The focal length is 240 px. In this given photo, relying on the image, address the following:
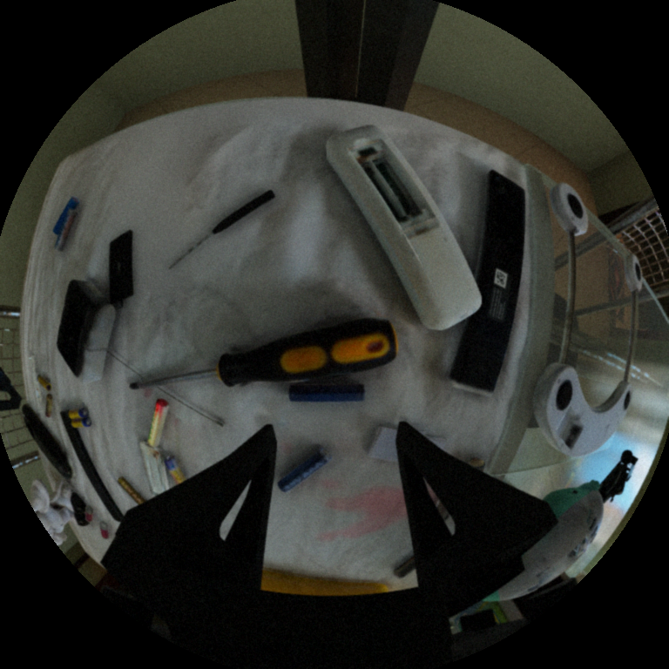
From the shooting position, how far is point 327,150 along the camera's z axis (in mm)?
118

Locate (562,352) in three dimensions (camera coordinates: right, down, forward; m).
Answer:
(0.184, 0.014, 0.132)

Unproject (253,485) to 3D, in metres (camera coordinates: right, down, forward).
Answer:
(-0.034, 0.063, 0.082)

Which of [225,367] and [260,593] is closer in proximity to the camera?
[260,593]

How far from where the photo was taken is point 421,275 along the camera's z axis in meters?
0.12

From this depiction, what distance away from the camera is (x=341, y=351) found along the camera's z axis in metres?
0.11

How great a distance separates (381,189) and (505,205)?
0.10 metres

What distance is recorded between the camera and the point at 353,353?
0.368 feet

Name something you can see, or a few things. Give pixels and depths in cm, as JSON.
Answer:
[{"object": "boxy electronic gadget", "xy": [97, 318], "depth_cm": 11.4}, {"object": "yellow battery", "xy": [154, 426], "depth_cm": 13.3}, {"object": "dark blue battery", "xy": [333, 392], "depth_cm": 13.1}, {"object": "white remote", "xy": [440, 278], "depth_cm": 11.5}, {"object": "slim black remote", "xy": [508, 251], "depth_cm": 12.5}, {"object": "glass platform", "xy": [589, 268], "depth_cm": 13.3}]

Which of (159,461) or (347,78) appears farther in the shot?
(347,78)

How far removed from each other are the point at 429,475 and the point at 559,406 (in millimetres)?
155

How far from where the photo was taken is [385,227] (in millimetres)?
117

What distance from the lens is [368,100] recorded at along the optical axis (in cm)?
21.3

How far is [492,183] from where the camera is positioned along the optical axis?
12.2 cm

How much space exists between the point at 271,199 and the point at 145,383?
156 millimetres

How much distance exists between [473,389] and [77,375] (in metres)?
0.30

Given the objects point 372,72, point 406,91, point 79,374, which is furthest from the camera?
point 406,91

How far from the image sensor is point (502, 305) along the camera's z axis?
0.417 ft
